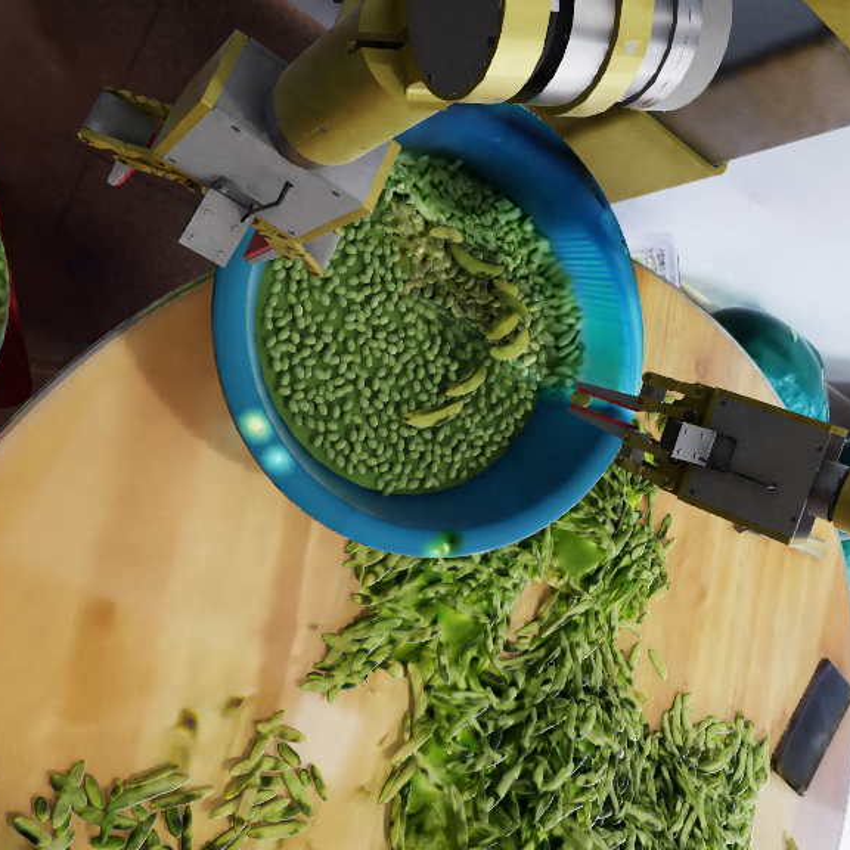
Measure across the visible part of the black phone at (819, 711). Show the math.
Real span ≈ 16.2 cm
Edge pixels: (785, 781), (839, 672)
Apparent span = √((839 - 785)² + (781 - 672)²) = 122 px
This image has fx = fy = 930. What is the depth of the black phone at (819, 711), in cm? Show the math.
Distance from the camera = focal length · real span / apparent span = 930 · 16.2 / 122 = 123.5 cm
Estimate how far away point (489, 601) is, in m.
0.904
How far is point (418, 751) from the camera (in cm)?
88.4
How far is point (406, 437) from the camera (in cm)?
83.2
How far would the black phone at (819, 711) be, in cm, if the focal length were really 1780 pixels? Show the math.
Distance from the camera = focal length · real span / apparent span = 1780 · 16.2 / 122 = 236.4 cm
